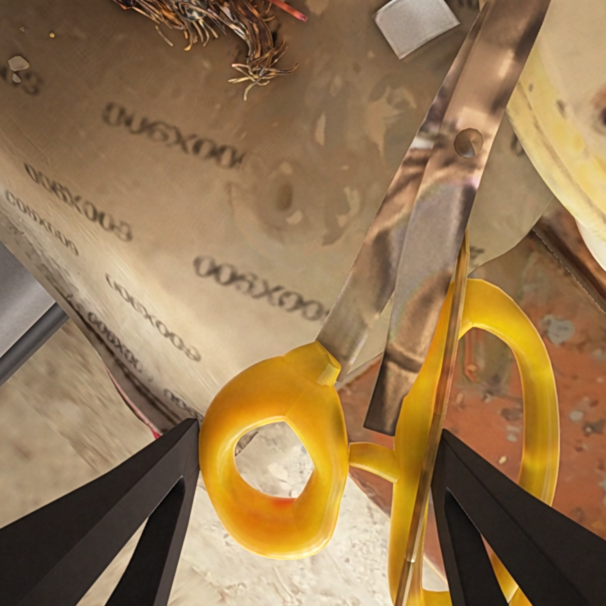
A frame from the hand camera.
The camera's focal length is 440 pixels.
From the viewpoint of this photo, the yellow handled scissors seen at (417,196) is 0.10 m away.
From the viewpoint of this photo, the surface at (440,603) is 0.12 m away.
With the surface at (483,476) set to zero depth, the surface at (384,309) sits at 0.12 m.
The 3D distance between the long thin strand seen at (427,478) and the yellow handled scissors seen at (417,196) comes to 0.07 m.
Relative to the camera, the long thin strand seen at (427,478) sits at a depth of 0.10 m.
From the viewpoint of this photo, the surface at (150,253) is 0.21 m away.
